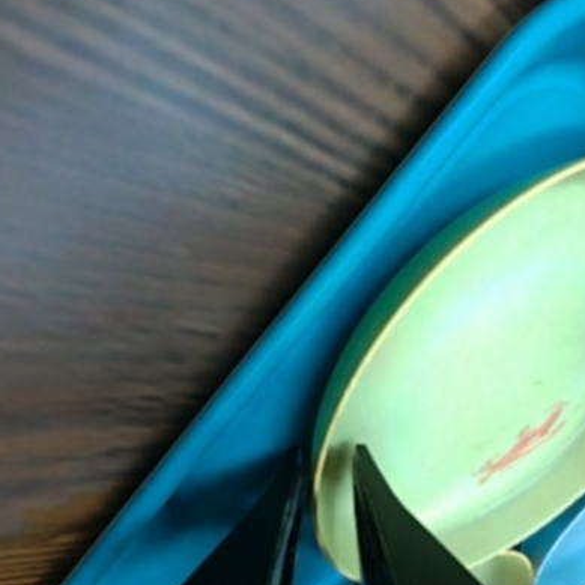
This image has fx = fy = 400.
Input: How long would a straight line from the point at (220, 411) to the point at (95, 327) be? In centimeters, please. Leave out the unit.
Output: 3.5
Input: Of the point at (561, 557) and the point at (307, 110), which has the smaller depth?
Output: point at (307, 110)
Input: Estimate the distance from the camera to the point at (220, 411). In centimeters, please. Leave out the unit.
Output: 9.2
Input: Estimate the distance from the camera to the point at (155, 65). In centimeters, please. Leave out the unit.
Output: 8.2
Input: Estimate the distance from the camera to the point at (116, 71). In centimeters, please. Leave out the unit.
Output: 8.0
Input: Camera-to-point at (17, 441) range? In centimeters, please. Leave out the unit.
Output: 10.0
Input: Can you tell how far the point at (95, 327) is from the camera? In centimeters, please. Leave out the unit.
Output: 9.6
Input: I'm wondering how far the point at (116, 71) is from the point at (155, 65). In centimeters, please. Leave out the unit.
Output: 0.7
